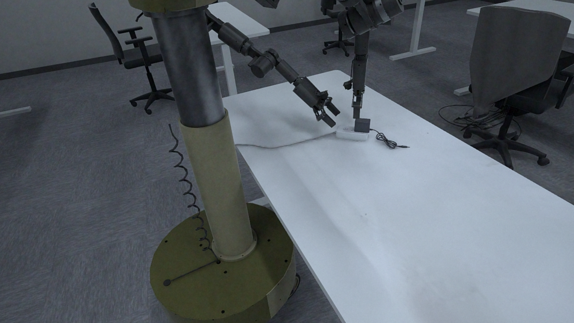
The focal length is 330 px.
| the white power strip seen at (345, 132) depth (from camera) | 1.27 m |
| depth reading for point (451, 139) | 1.23 m |
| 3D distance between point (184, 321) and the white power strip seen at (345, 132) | 0.90 m |
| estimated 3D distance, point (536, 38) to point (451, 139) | 0.90 m |
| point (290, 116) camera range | 1.46 m |
